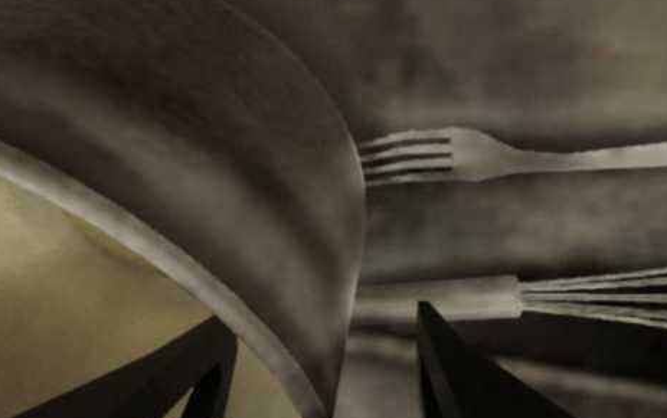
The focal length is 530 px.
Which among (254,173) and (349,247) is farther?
(349,247)

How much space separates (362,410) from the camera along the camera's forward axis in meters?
0.259

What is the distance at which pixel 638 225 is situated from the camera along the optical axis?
21.1 cm

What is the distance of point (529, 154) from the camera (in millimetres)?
188

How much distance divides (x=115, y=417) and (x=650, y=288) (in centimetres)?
22.5

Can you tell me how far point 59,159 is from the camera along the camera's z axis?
0.298 feet

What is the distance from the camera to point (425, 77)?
0.644 feet

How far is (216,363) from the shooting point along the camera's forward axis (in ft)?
0.455

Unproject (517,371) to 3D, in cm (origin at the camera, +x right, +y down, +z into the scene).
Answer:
(9.8, 8.6, 27.4)

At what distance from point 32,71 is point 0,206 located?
0.159 metres

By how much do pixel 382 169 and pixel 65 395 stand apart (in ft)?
0.463

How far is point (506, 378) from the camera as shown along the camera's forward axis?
90 millimetres

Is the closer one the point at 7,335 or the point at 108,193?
the point at 108,193

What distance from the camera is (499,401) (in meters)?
0.082

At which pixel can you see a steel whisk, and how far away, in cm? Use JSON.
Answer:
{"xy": [388, 300], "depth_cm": 24.3}

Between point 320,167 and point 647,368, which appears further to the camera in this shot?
point 647,368

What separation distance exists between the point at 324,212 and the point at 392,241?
0.358 ft

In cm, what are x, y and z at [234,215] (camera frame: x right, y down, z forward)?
(-2.0, 0.1, 10.9)
